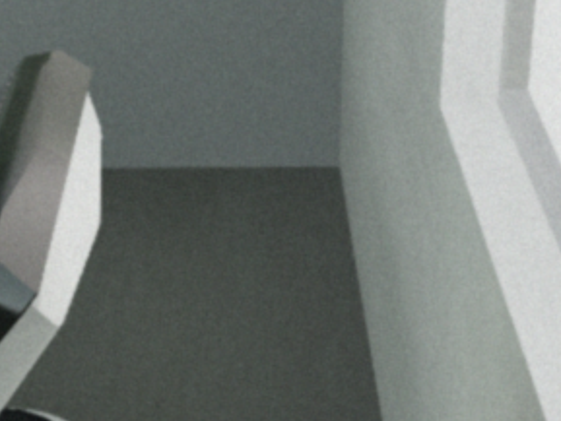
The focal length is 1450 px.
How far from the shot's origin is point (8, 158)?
138.7 cm

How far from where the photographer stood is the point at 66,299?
4.365 feet

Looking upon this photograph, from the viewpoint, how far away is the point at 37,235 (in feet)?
4.268

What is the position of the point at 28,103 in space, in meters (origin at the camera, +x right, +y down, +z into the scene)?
(-0.264, -0.112, 1.503)

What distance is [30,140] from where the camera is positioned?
4.691 ft

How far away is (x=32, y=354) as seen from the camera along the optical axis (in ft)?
4.236

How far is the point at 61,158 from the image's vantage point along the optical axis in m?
1.450

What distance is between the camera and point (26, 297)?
1226 millimetres

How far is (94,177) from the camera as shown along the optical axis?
155.3 cm

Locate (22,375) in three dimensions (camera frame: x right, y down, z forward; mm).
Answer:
(-234, 150, 1306)

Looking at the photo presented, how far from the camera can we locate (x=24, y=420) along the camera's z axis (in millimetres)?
3118
